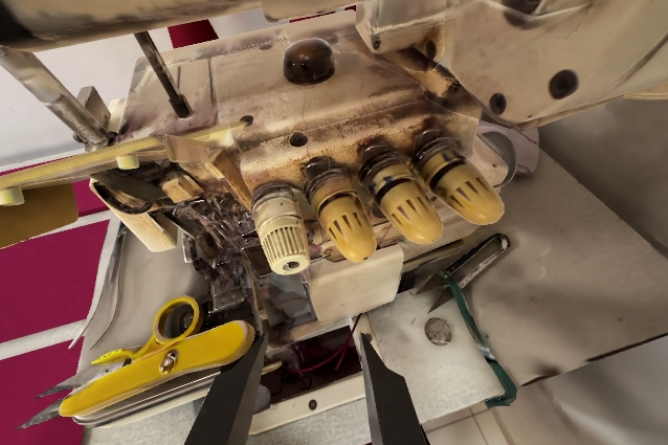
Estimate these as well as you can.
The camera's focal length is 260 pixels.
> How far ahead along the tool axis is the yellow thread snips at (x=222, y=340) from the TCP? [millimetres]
about 7 mm
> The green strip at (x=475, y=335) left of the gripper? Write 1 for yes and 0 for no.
0
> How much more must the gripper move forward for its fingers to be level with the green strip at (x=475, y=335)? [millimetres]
about 76 mm
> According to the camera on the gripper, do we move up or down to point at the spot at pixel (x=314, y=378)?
down
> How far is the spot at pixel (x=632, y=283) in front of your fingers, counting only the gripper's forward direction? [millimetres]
about 101 mm
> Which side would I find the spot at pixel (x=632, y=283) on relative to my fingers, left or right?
right
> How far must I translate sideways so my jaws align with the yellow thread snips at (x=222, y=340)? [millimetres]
49 mm to the left
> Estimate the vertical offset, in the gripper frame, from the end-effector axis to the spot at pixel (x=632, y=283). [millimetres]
26 mm down
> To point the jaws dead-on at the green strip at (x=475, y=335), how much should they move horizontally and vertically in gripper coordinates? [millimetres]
134 mm to the right, then 61 mm down
